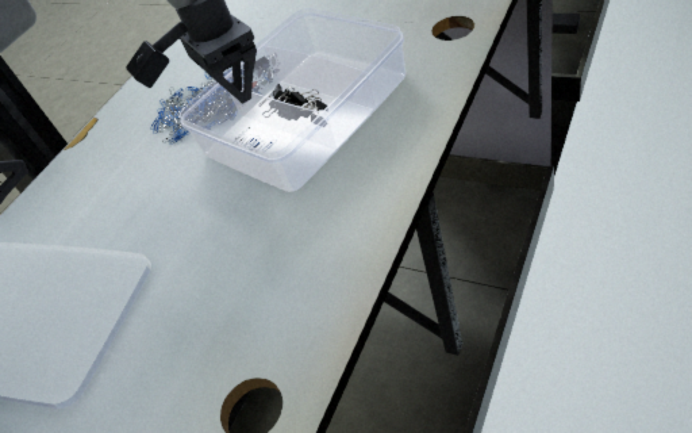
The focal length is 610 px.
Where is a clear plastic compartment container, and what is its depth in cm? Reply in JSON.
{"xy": [349, 69], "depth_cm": 82.8}
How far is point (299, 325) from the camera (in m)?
0.649
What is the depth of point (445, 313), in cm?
92.9
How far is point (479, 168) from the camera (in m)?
1.696
